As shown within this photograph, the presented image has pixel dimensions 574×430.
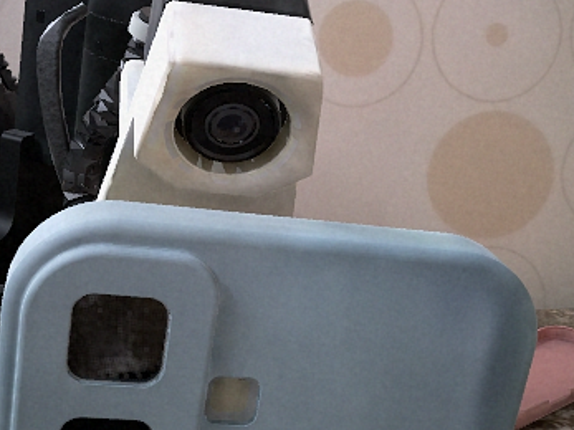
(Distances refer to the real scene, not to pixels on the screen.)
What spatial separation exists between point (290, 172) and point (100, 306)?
77 millimetres

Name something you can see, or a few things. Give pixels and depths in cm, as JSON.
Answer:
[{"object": "light blue phone case", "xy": [454, 333], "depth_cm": 13.6}]

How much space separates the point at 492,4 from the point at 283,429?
68.4cm

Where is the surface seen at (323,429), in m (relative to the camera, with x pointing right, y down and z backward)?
(0.005, 0.030, -0.136)

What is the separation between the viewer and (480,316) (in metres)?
0.135

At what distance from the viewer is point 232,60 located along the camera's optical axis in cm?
17.6

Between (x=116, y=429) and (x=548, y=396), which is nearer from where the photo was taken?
(x=116, y=429)

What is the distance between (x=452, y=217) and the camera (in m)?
0.807

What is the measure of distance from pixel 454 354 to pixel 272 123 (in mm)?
69

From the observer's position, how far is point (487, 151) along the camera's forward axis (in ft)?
2.618

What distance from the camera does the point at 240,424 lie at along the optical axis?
134 mm

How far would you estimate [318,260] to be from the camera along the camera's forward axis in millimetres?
128

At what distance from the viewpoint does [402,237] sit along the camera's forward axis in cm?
13.5

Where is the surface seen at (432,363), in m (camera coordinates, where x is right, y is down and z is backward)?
(0.020, 0.021, -0.136)

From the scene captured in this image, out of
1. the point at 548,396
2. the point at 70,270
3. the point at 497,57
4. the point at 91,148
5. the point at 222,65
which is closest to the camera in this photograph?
the point at 70,270

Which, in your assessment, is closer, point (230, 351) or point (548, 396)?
point (230, 351)

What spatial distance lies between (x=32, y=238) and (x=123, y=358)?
0.064 feet

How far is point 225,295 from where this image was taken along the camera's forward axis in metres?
0.127
